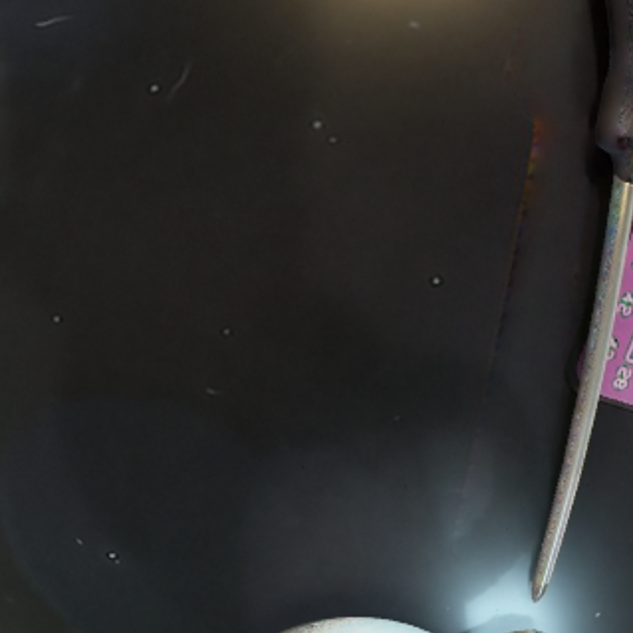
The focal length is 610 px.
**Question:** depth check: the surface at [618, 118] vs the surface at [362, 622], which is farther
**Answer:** The surface at [362, 622] is the farther one.

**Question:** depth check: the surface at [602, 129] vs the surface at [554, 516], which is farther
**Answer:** The surface at [554, 516] is the farther one.

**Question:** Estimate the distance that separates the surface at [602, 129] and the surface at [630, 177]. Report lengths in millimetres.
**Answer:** Roughly 10 mm in a straight line.

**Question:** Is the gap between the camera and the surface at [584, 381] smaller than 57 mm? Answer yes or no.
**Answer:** No

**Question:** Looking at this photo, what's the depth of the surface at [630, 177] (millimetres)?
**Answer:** 100 mm.

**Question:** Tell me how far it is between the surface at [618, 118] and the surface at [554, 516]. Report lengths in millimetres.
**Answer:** Looks like 86 mm.

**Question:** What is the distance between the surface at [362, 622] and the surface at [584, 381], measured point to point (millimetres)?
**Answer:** I get 78 mm.

